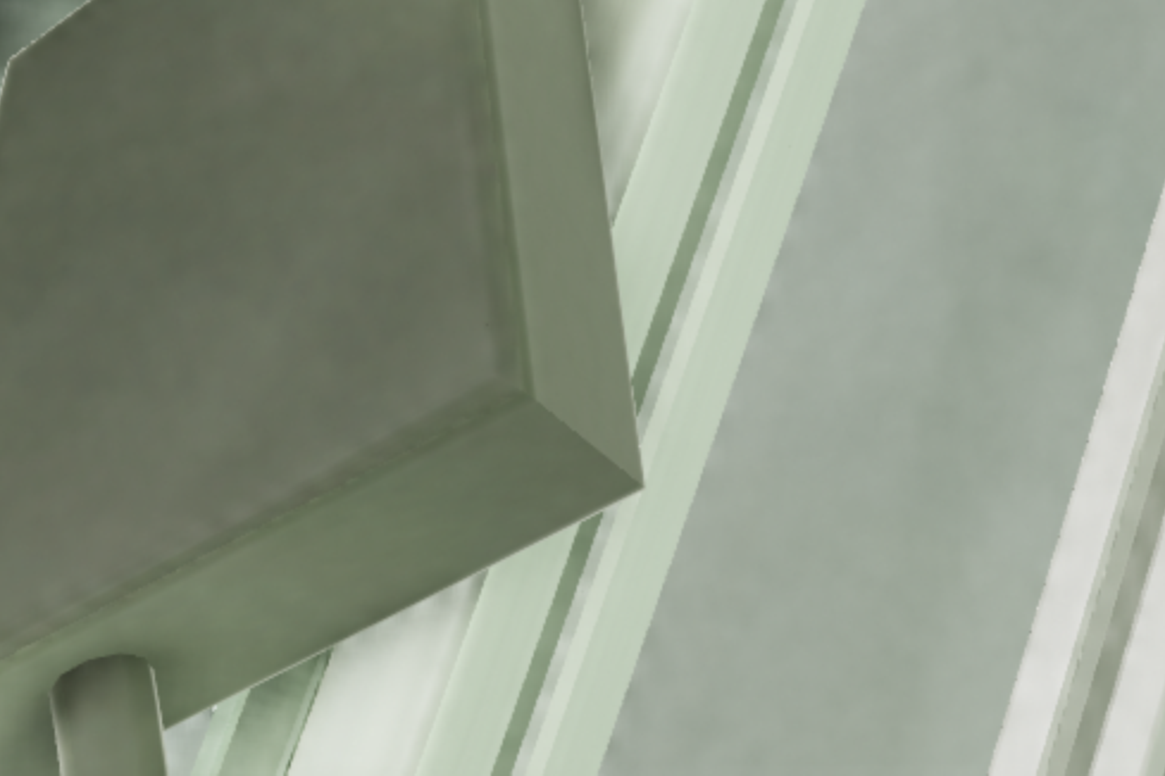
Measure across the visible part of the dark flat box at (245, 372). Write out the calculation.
Actual size ≈ 8.0 cm
Endpoints: (12, 57), (418, 604)
Size in the image = √((418 - 12)² + (604 - 57)²) = 681 px
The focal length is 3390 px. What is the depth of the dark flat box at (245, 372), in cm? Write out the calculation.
Depth = focal length × actual size / size in the image = 3390 × 8.0 / 681 = 39.8 cm
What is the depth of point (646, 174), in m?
0.405
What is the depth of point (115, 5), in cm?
39.6
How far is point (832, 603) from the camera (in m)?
1.191
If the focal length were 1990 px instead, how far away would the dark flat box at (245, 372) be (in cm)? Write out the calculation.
Depth = focal length × actual size / size in the image = 1990 × 8.0 / 681 = 23.4 cm
